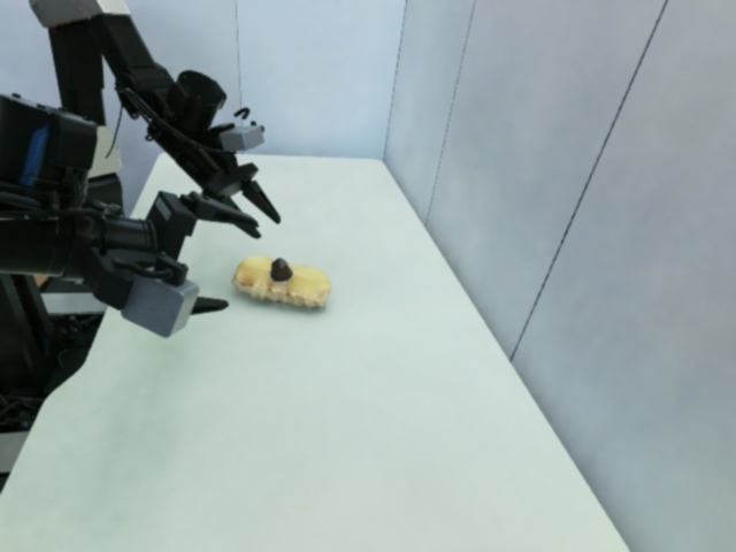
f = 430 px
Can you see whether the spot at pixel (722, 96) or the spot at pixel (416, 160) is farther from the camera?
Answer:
spot at pixel (416, 160)
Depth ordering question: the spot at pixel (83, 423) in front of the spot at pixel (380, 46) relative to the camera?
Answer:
Yep.
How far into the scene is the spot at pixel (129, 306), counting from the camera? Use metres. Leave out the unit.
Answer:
0.319
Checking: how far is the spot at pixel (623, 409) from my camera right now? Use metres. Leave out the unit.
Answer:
0.433
